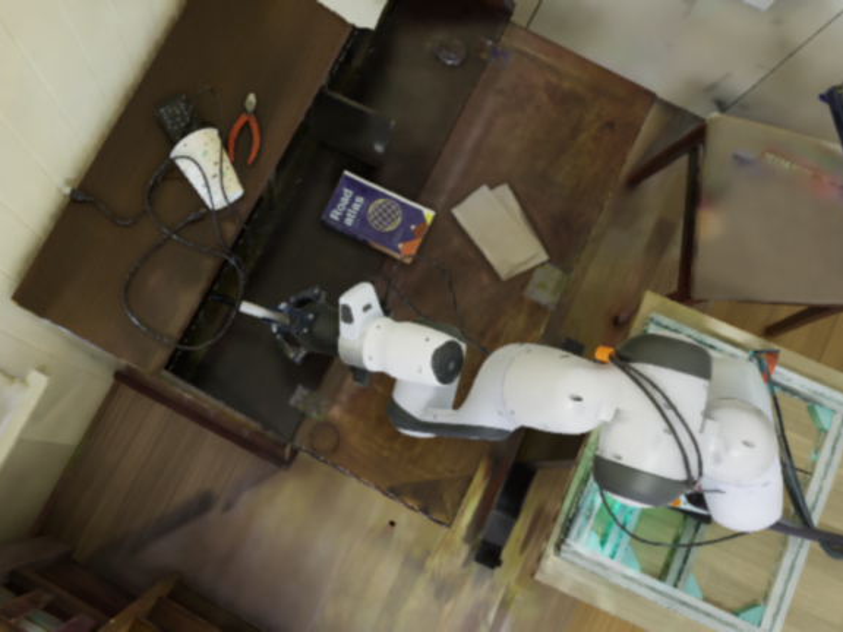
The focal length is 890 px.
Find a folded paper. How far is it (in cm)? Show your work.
Location: (492, 226)
Edge pixels: (475, 191), (521, 272)
Span in pixels = √((521 - 475)² + (272 - 191)²) = 93 px
Physical span ≈ 18.1 cm
Distance from the camera = focal length · physical span / span in pixels = 890 · 18.1 / 93 = 173.2 cm
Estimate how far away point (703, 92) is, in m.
2.50
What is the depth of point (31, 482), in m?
2.18
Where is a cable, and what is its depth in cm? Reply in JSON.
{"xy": [195, 215], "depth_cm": 144.5}
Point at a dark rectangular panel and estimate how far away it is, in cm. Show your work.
Location: (351, 135)
Edge pixels: (313, 110), (386, 143)
Span in pixels = √((386 - 313)² + (143 - 110)²) = 80 px
Physical span ≈ 14.7 cm
Distance from the camera = focal length · physical span / span in pixels = 890 · 14.7 / 80 = 163.5 cm
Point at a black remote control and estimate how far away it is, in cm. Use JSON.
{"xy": [173, 126], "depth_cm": 146.1}
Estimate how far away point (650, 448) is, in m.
1.05
